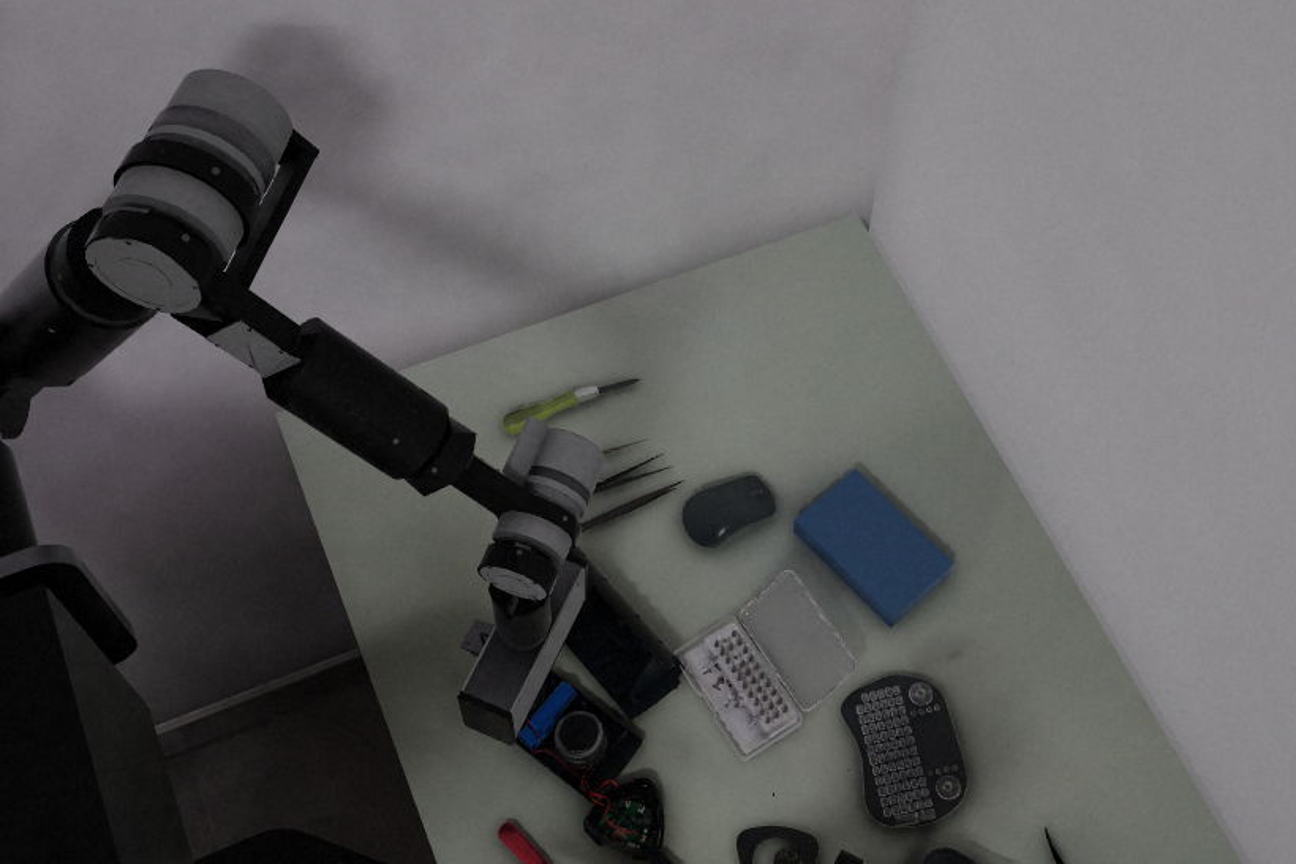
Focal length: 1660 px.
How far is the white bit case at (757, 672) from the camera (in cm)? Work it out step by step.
Physical span ≈ 13.8 cm
Edges: (709, 706), (829, 622)
Apparent span = √((829 - 709)² + (706 - 622)²) = 146 px
Distance from the camera = focal length × physical span / apparent span = 1660 × 13.8 / 146 = 156.9 cm
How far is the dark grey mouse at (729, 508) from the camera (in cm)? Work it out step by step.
Physical span ≈ 9.4 cm
Edges: (685, 530), (769, 489)
Apparent span = √((769 - 685)² + (530 - 489)²) = 93 px
Distance from the camera = focal length × physical span / apparent span = 1660 × 9.4 / 93 = 167.8 cm
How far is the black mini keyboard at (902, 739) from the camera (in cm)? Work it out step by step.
Physical span ≈ 14.3 cm
Edges: (886, 676), (925, 824)
Apparent span = √((925 - 886)² + (824 - 676)²) = 153 px
Distance from the camera = focal length × physical span / apparent span = 1660 × 14.3 / 153 = 155.2 cm
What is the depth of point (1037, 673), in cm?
160.4
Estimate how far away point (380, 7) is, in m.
1.287
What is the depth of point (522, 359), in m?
1.749
